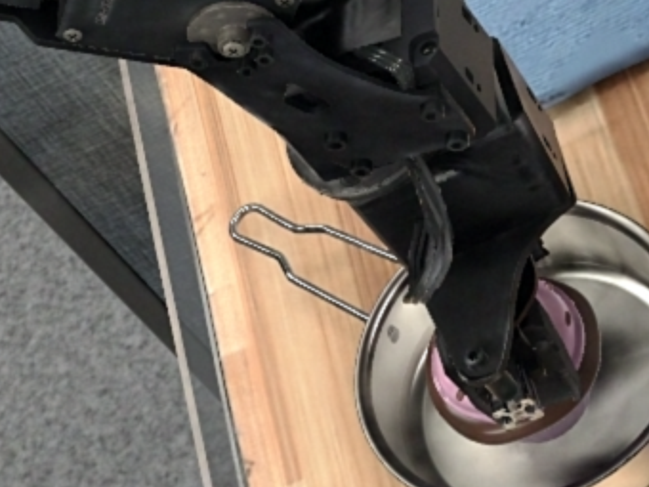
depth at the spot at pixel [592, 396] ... 0.59 m.
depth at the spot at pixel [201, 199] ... 0.69 m.
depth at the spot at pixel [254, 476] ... 0.63 m.
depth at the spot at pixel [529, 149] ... 0.48 m.
